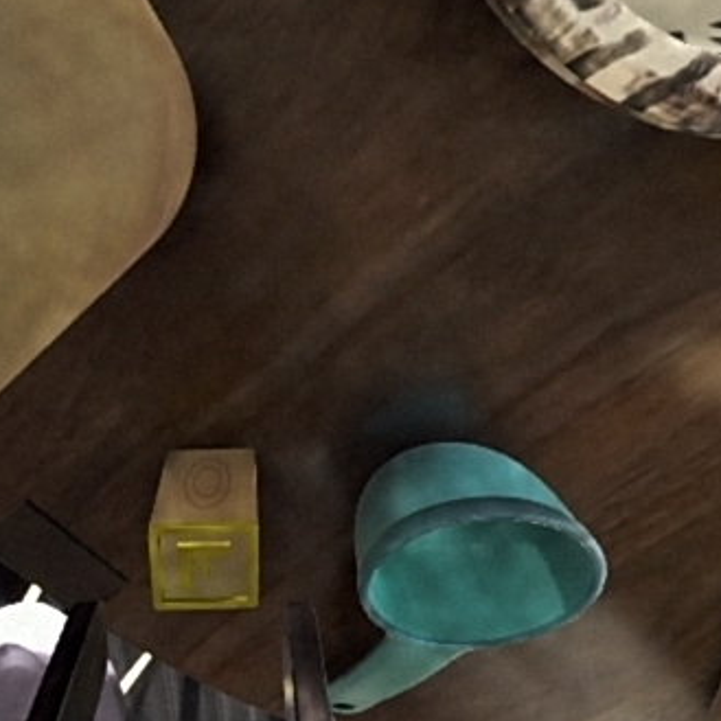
Point (211, 9) has a depth from the camera of 8.0 cm.
Of the blue measuring spoon @ (522, 568) and the wooden letter block @ (211, 513), the camera is closer to the wooden letter block.
The image puts point (279, 435) at a depth of 14.3 cm.
